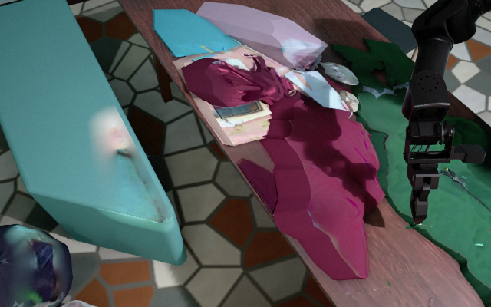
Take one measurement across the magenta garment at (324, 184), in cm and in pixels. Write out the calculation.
Real span ≈ 55.4 cm
Endpoints: (310, 105), (343, 280)
Span in pixels = √((343 - 310)² + (280 - 105)²) = 178 px
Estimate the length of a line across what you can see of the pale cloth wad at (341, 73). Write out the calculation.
Real span ≈ 18.1 cm
Endpoints: (318, 62), (359, 82)
Span in pixels = √((359 - 318)² + (82 - 62)²) = 46 px
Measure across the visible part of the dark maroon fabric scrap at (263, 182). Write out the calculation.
Real span ≈ 7.7 cm
Endpoints: (254, 189), (274, 176)
Span in pixels = √((274 - 254)² + (189 - 176)²) = 24 px
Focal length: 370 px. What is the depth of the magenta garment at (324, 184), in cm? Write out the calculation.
Distance = focal length × real span / span in pixels = 370 × 55.4 / 178 = 115.2 cm
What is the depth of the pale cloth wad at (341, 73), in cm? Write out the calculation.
Distance = focal length × real span / span in pixels = 370 × 18.1 / 46 = 145.6 cm
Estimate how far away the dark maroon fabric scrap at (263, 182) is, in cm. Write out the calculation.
Distance = focal length × real span / span in pixels = 370 × 7.7 / 24 = 118.7 cm
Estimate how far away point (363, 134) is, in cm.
123.3
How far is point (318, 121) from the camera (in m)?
1.204
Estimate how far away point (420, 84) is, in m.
0.853
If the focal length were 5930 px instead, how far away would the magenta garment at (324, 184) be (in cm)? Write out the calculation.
Distance = focal length × real span / span in pixels = 5930 × 55.4 / 178 = 1845.6 cm
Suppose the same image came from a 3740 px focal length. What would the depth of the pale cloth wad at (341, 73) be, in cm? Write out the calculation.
Distance = focal length × real span / span in pixels = 3740 × 18.1 / 46 = 1471.6 cm
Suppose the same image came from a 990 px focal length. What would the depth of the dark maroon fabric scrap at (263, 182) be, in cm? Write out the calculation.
Distance = focal length × real span / span in pixels = 990 × 7.7 / 24 = 317.6 cm
